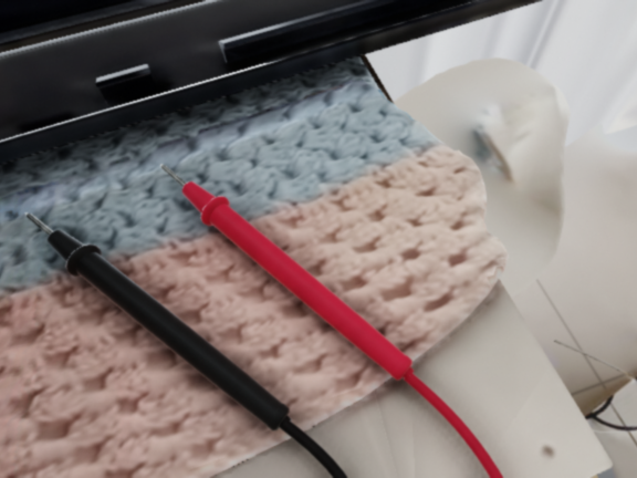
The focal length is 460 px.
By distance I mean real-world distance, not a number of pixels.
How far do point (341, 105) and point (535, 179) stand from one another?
0.640ft

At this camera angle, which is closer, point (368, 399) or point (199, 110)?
point (368, 399)

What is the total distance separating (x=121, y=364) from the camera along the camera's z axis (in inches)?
5.46

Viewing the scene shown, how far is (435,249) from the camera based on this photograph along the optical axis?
6.04 inches

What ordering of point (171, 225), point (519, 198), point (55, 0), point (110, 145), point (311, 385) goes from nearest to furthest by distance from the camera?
point (311, 385) < point (171, 225) < point (110, 145) < point (55, 0) < point (519, 198)

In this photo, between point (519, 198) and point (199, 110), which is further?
point (519, 198)

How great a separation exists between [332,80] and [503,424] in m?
0.15

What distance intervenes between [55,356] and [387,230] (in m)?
0.11

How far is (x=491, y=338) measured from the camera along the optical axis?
0.475 ft

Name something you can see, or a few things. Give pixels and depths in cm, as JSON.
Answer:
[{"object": "red meter test probe", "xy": [228, 218], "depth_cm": 15.4}, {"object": "black meter test probe", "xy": [165, 326], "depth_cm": 13.5}]

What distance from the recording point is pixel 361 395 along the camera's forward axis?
0.441 feet

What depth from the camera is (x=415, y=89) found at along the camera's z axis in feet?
1.25

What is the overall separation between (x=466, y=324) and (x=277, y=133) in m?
0.10

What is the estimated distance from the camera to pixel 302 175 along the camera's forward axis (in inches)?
6.87

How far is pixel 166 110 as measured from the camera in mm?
176

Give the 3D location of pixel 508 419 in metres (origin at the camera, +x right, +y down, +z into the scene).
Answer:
(0.055, 0.052, 0.132)

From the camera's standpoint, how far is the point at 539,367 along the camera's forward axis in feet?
0.46

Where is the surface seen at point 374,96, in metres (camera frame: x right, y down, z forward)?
(0.024, -0.060, 0.195)
